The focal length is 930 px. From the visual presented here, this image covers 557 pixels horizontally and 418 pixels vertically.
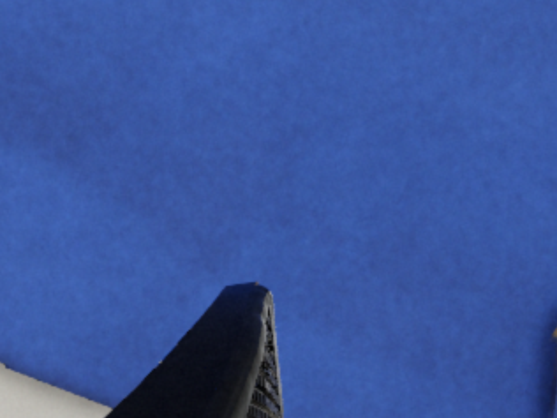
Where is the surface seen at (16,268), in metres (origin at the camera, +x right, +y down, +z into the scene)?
(-0.080, 0.017, 0.302)

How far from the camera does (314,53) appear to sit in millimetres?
268

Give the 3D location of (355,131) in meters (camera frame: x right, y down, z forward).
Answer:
(0.023, -0.023, 0.270)

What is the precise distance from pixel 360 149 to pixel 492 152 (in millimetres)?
39

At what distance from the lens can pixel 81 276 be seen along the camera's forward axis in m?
0.298

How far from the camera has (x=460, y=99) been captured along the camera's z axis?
0.857ft

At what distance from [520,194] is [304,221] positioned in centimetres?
6.4

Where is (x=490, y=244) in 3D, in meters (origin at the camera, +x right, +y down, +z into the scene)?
(0.062, 0.010, 0.268)

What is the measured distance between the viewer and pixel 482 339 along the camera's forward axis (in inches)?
10.77

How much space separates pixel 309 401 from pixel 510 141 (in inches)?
3.90

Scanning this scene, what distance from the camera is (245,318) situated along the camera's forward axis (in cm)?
10.6

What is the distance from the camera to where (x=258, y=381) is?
3.86 inches

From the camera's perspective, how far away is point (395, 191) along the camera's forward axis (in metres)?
0.271

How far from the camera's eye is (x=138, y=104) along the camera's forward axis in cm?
28.3

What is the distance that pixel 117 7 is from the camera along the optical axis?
0.916 ft
